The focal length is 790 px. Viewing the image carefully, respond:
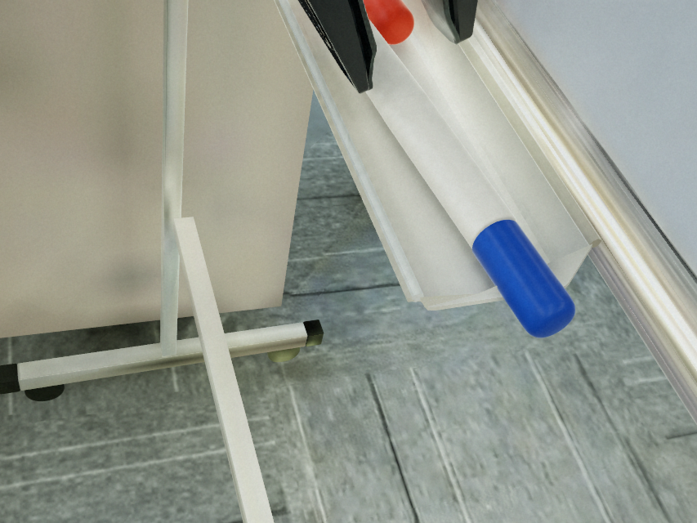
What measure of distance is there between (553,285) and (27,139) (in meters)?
0.736

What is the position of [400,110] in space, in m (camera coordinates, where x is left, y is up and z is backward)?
(-0.012, 0.033, -0.176)

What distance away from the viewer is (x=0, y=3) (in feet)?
2.200

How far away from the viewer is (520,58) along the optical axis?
17.9 cm

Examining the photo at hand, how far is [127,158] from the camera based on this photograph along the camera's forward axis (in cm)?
83.4

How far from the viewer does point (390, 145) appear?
0.598 feet

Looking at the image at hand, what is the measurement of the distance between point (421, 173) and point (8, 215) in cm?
77.6

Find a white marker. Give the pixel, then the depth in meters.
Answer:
(408, 121), 0.173 meters

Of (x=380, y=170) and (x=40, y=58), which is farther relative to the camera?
(x=40, y=58)

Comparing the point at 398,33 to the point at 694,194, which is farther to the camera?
the point at 398,33

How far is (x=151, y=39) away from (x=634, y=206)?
2.164 feet

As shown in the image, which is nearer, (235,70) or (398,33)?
(398,33)

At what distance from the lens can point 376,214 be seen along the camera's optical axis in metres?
0.160

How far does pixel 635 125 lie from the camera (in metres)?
0.149

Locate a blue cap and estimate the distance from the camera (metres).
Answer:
(523, 269), 0.149 metres

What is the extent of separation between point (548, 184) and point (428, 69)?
2.25 inches

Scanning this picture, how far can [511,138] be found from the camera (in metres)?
0.176

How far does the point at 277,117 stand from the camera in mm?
847

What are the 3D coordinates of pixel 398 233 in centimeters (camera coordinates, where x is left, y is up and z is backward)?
(-1.0, 0.6, -16.4)
